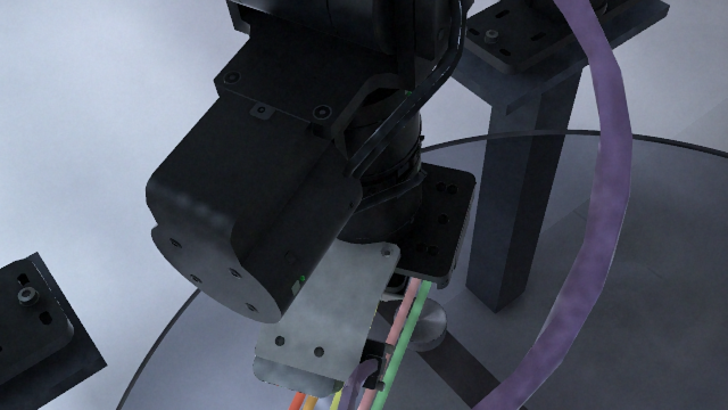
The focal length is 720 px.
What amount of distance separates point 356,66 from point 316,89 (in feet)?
0.056

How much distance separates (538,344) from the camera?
0.148 metres

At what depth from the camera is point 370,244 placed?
1.147 ft

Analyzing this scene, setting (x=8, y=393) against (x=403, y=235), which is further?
(x=8, y=393)

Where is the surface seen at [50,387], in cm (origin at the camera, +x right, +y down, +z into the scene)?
(-18.6, 10.8, 42.6)

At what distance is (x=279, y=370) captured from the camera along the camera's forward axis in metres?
0.344

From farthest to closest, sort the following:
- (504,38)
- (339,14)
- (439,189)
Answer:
(504,38) > (439,189) > (339,14)

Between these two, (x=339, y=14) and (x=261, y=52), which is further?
(x=261, y=52)

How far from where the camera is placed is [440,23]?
9.04 inches

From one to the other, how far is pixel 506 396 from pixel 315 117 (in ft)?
0.401

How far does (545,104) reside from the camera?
66.8cm

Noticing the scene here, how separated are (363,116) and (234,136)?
0.056m

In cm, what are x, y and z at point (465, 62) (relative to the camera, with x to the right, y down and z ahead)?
(8.6, -12.1, 60.9)

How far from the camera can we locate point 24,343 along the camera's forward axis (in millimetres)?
411

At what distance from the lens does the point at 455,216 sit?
0.362m

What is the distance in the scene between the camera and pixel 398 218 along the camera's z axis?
0.341m

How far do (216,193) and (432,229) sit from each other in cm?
15.5
